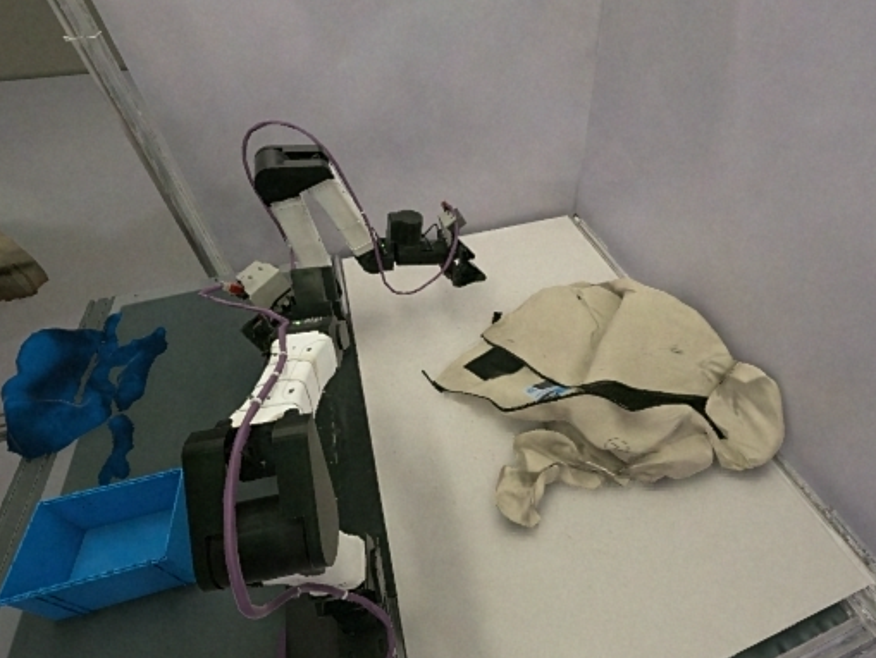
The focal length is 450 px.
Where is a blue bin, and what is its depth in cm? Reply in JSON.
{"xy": [64, 571], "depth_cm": 68.0}
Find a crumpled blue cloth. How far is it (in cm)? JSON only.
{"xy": [47, 388], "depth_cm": 88.3}
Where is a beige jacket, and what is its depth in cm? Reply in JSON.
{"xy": [635, 402], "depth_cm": 93.1}
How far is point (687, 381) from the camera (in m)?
0.912
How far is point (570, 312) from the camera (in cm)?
103.3
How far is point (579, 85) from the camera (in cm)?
118.1
